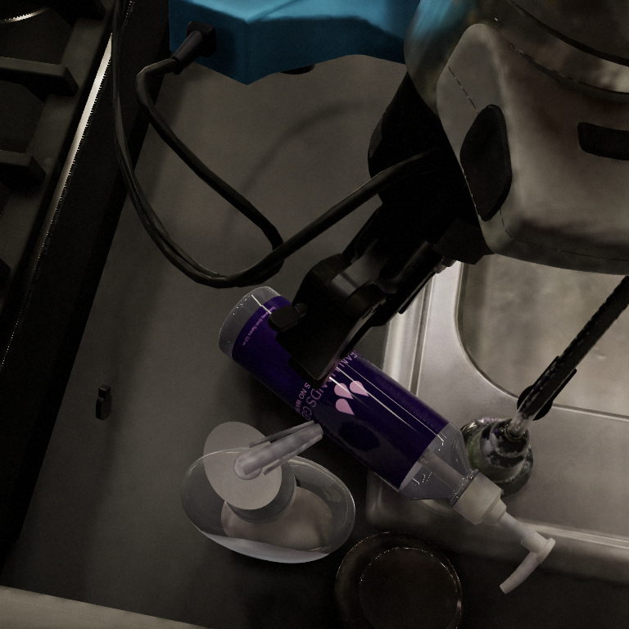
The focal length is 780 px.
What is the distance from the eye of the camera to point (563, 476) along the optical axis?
0.447 meters

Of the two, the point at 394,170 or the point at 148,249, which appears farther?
the point at 148,249

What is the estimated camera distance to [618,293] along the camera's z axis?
307mm

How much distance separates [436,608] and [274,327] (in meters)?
0.202

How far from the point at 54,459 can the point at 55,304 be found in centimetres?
9.3

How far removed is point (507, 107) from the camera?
0.729 feet

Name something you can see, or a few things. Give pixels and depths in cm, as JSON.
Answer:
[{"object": "faucet", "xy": [584, 345], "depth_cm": 32.3}]

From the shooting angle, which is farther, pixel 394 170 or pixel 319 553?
pixel 319 553

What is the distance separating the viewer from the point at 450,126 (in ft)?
0.815

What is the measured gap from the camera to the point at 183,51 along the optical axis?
0.837 feet

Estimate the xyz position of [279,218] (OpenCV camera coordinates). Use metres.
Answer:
(-0.023, -0.063, 0.515)

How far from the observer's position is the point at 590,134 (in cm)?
22.4

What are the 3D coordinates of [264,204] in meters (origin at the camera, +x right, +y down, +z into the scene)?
(-0.033, -0.073, 0.519)

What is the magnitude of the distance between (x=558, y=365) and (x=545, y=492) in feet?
0.454

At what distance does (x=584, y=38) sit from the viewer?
21.8 cm

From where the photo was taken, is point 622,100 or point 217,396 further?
point 217,396

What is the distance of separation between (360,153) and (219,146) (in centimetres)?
9.7

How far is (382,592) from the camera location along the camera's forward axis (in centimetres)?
38.5
